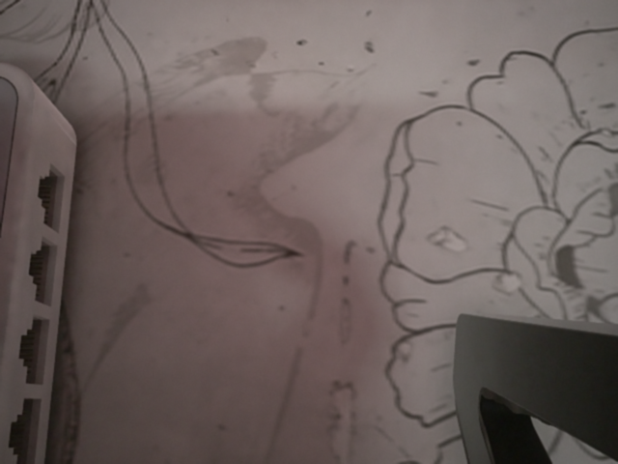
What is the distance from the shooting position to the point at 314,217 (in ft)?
0.43

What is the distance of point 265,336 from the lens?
124mm

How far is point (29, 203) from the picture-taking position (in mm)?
112

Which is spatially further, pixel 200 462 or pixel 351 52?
pixel 351 52

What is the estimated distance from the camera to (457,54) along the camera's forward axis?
13.9 cm

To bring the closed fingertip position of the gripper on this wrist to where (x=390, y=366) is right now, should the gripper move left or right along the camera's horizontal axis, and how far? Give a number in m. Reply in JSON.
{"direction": "right", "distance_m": 0.033}

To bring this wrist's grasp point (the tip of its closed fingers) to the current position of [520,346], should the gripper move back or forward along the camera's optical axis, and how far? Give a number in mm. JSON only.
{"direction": "back", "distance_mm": 28}

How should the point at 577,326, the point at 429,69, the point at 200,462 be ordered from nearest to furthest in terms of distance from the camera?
the point at 577,326, the point at 200,462, the point at 429,69

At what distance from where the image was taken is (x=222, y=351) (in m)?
0.12

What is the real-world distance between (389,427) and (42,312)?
0.220ft

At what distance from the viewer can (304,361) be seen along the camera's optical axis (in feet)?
0.40

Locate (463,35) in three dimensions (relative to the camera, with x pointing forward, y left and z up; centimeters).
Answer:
(14.1, -3.4, 4.3)

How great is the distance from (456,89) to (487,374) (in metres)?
0.07

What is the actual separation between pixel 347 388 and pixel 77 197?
0.221ft

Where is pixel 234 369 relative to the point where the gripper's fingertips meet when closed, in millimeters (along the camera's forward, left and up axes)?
(24, -3, -8)

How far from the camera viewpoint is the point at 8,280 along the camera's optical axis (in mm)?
105

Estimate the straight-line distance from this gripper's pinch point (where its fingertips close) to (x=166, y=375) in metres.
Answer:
0.03

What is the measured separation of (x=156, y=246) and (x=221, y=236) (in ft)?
0.04

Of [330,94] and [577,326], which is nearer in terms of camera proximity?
[577,326]

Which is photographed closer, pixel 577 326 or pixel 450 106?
pixel 577 326

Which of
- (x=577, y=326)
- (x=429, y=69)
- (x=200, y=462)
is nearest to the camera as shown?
(x=577, y=326)

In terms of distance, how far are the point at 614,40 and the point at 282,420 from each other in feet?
0.35

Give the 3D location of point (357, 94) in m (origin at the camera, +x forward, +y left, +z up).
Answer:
(0.137, -0.010, 0.030)

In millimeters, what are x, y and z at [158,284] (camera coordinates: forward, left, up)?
(127, 30, -10)

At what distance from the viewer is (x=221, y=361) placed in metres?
0.12

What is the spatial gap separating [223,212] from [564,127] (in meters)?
0.07

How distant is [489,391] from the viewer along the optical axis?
0.267 ft
